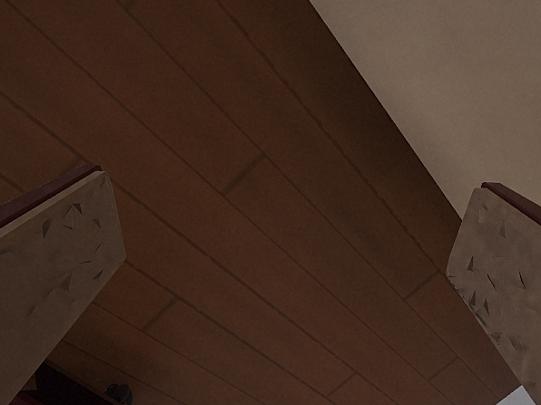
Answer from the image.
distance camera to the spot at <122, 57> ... 22 inches.
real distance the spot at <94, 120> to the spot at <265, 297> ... 21 inches.
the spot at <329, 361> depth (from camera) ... 35 inches.
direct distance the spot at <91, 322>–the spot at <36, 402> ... 9 inches.
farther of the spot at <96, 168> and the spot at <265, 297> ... The spot at <265, 297>.
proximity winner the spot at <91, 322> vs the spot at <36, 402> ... The spot at <36, 402>.
